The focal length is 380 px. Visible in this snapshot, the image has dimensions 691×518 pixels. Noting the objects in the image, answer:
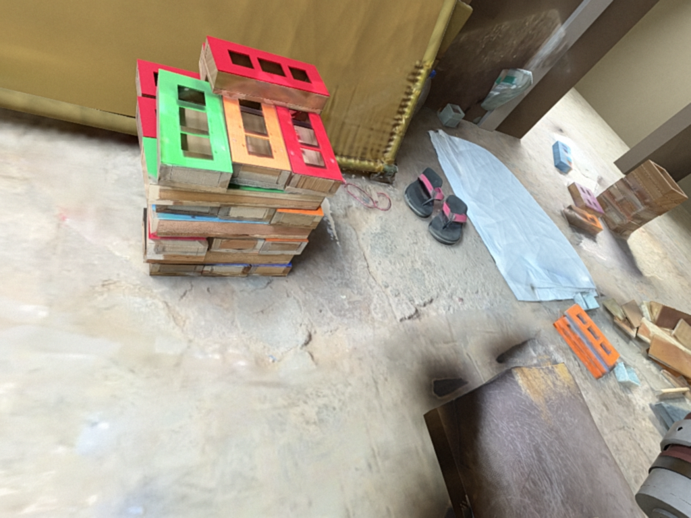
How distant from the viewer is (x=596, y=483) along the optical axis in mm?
772

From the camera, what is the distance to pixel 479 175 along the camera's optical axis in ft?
4.70

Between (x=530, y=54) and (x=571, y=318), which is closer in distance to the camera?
(x=571, y=318)

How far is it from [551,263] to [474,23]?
0.89 meters

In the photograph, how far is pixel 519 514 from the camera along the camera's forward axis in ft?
2.13

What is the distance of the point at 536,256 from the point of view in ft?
4.16

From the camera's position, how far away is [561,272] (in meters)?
1.28

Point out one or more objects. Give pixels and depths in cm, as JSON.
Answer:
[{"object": "red rectangular block", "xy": [234, 76], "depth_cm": 53.0}, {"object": "green rectangular block", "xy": [183, 129], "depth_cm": 47.3}, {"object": "brown box", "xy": [654, 175], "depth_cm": 166.8}]

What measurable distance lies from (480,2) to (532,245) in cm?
84.5

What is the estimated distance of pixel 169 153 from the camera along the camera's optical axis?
1.444 ft

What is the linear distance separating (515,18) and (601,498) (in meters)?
1.48

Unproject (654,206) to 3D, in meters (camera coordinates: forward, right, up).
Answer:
(1.665, 1.363, 0.234)

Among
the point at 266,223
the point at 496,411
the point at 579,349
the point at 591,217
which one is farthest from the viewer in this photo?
the point at 591,217

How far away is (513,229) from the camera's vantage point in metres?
1.30

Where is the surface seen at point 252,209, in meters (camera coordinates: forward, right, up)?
(0.565, -0.139, 0.074)

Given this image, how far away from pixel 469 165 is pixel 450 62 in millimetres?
402

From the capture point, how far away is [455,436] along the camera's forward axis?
0.68 meters

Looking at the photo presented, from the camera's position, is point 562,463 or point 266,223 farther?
point 562,463
